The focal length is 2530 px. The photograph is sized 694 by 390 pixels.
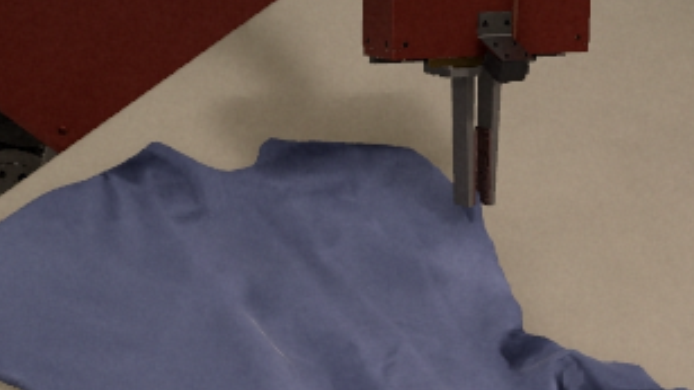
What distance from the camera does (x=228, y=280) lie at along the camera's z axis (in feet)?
5.55

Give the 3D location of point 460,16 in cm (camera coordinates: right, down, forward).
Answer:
(7.9, -12.3, 175.8)

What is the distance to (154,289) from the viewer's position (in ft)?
5.53

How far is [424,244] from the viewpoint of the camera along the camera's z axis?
179.9 centimetres

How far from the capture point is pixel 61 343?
1629 millimetres

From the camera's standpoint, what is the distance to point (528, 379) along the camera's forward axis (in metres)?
1.71

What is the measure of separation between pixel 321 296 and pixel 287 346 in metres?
0.05

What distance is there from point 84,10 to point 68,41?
54 mm

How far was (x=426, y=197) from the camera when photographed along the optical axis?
182.9 centimetres

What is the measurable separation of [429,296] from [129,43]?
0.67m

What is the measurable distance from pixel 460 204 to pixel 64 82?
588 millimetres

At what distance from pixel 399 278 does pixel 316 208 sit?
0.09m

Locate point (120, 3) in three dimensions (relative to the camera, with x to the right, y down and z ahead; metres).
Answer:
(-0.213, -0.180, 2.389)

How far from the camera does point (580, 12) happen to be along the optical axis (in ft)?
5.93

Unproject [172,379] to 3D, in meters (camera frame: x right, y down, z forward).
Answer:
(-0.113, 0.119, 1.627)

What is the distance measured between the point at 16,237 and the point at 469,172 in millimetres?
327

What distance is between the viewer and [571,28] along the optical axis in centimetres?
180.4

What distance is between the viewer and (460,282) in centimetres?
178.0
